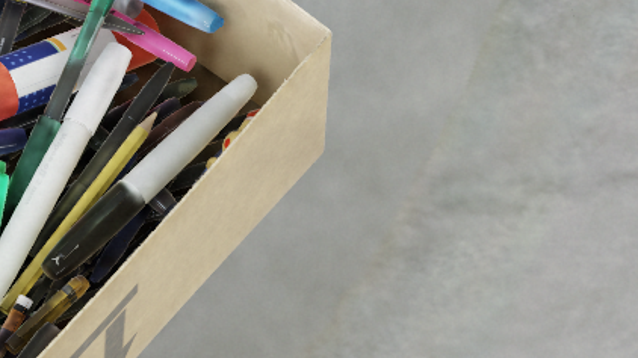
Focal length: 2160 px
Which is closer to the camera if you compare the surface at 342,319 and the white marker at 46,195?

white marker at 46,195

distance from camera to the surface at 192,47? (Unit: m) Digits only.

1.03

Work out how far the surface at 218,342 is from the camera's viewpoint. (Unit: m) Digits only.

1.48

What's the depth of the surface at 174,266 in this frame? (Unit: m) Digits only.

0.93

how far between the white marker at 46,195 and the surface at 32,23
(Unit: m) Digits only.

0.10

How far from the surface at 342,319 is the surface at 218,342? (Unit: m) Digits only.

0.09

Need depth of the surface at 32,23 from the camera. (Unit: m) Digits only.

1.01

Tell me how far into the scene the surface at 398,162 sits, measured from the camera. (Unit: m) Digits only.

1.55

